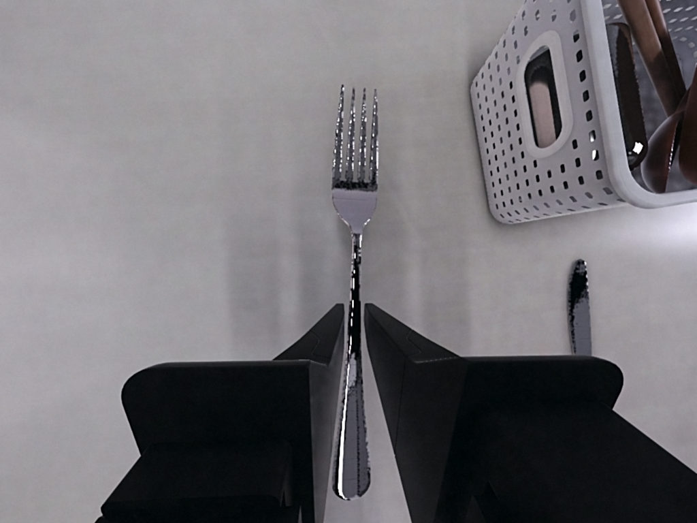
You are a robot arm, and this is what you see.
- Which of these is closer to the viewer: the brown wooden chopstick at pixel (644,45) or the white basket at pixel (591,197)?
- the brown wooden chopstick
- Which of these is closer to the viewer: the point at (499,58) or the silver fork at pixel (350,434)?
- the silver fork at pixel (350,434)
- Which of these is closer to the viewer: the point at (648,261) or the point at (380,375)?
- the point at (380,375)
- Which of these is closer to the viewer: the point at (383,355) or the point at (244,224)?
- the point at (383,355)
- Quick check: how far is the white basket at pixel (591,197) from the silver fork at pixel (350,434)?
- 27.0 centimetres
